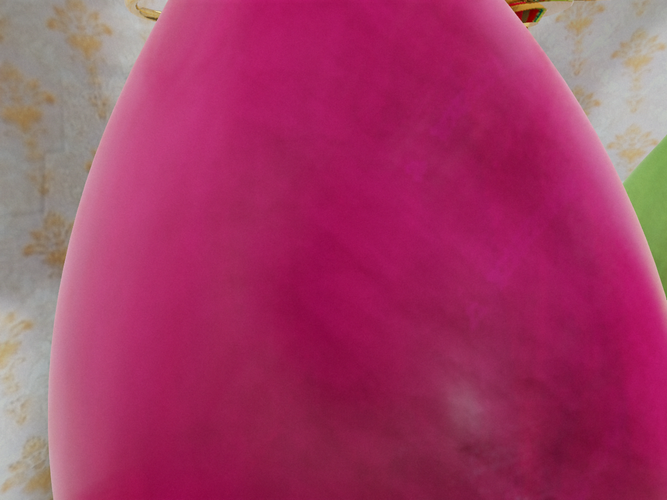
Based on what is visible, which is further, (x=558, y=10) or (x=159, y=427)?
(x=558, y=10)

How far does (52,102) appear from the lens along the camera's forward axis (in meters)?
0.391

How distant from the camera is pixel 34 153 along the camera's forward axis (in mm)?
381

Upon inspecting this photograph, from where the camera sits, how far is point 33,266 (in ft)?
1.258

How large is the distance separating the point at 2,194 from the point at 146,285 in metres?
0.424

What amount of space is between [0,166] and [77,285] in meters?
0.417

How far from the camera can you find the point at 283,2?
0.033 metres

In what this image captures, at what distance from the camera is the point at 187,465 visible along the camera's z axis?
0.094ft

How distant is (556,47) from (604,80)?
3.31 inches

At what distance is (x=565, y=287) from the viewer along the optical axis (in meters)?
0.030

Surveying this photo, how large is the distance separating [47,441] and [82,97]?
318 mm

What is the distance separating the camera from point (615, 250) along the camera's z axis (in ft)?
0.110

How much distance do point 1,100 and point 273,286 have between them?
44.5cm

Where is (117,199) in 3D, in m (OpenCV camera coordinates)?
(-0.017, -0.004, 0.034)

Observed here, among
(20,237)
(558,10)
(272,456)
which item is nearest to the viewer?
(272,456)

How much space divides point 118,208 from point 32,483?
1.576ft

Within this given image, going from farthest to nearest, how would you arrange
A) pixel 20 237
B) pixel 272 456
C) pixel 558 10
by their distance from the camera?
pixel 20 237 → pixel 558 10 → pixel 272 456

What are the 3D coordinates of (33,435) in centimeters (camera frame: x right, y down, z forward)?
(-26.5, 16.4, 38.7)

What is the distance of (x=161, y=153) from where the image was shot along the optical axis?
0.107ft

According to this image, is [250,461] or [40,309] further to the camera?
[40,309]

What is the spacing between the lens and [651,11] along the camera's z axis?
57.7 cm

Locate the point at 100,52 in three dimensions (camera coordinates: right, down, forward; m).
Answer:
(-0.225, -0.191, 0.425)
